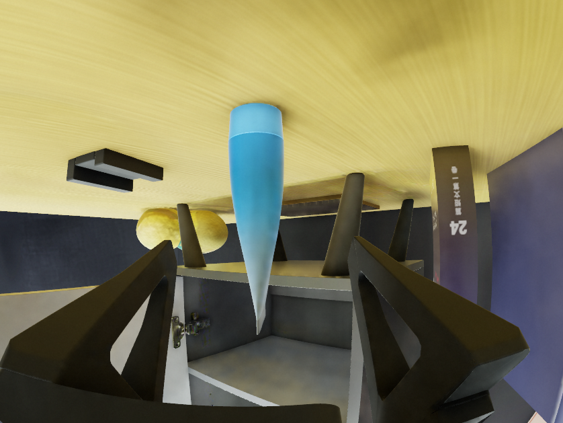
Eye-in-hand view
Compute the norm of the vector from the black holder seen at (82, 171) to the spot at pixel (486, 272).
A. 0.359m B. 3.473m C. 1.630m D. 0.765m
D. 0.765m
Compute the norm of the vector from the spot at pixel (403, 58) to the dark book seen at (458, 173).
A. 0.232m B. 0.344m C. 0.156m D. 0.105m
C. 0.156m
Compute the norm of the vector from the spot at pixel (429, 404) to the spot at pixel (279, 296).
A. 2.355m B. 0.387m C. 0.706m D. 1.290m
C. 0.706m
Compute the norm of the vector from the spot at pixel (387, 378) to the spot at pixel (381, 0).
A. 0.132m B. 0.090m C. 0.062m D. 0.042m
A. 0.132m
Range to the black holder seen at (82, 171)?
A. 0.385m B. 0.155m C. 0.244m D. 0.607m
C. 0.244m
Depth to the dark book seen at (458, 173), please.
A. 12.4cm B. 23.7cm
B. 23.7cm
